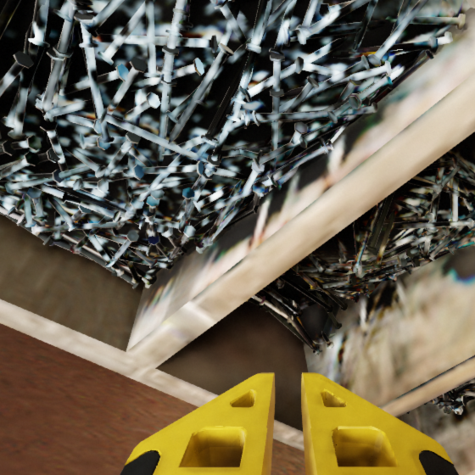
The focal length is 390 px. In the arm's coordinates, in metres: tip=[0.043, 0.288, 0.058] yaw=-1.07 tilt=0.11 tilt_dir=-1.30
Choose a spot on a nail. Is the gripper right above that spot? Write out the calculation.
Nail: at (52, 79)
Where the gripper would land: (270, 242)
Offset right in the image ~ -0.047 m
Offset up in the image ~ 0.073 m
Image right, in the arm's axes = (cos(yaw), sin(yaw)) = (cos(-1.07), sin(-1.07)) = (0.480, -0.877)
Image up, in the arm's axes = (-sin(yaw), cos(yaw)) = (0.877, 0.480)
Move = offset right * image right + offset up * image up = -0.047 * (0.480, -0.877) + 0.073 * (0.877, 0.480) = (0.041, 0.076) m
New position = tip + move = (0.043, 0.288) + (0.041, 0.076) = (0.084, 0.364) m
Distance to move = sqrt(0.041**2 + 0.076**2) = 0.086 m
Lined up (within 0.02 m)? 0.086 >= 0.02, so no
